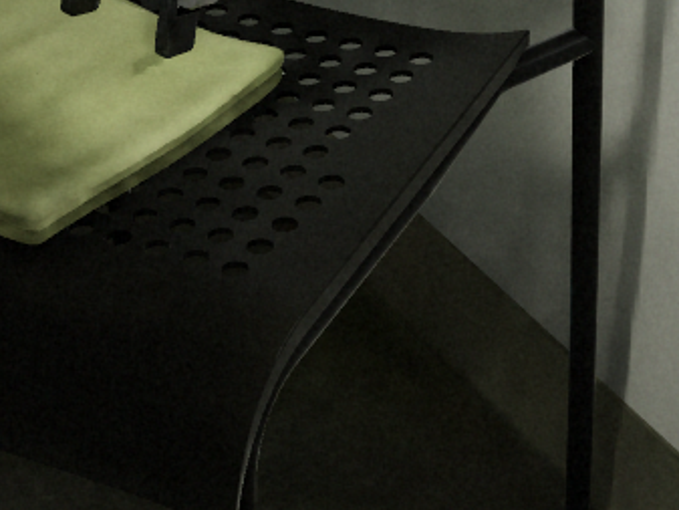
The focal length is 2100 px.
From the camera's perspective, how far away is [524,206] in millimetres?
1476

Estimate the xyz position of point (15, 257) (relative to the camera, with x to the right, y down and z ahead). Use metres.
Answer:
(-0.155, 0.001, 1.001)

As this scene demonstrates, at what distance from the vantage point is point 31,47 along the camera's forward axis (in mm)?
1117

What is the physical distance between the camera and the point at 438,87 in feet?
3.65

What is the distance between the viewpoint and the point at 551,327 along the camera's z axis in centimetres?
149.3

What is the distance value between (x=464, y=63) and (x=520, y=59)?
1.61 inches

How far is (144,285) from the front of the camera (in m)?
0.97

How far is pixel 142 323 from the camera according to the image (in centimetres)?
95.6

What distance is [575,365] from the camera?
1.35 meters

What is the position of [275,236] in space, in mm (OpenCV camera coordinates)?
(-31, -9, 997)

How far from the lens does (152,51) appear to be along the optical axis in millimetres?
1118
